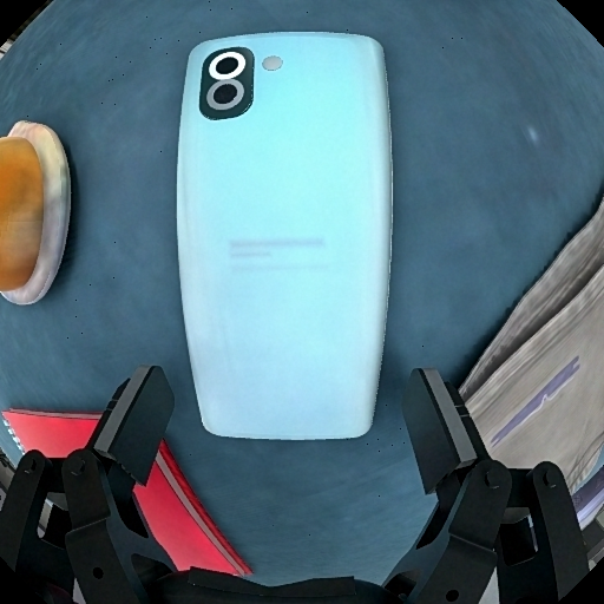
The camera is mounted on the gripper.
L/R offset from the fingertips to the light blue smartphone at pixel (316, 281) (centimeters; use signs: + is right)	1.1
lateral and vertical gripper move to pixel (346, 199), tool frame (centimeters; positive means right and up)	[2.0, 5.6]
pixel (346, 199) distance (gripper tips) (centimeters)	6.2
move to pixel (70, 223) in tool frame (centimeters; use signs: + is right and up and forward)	[-9.8, 5.6, 2.6]
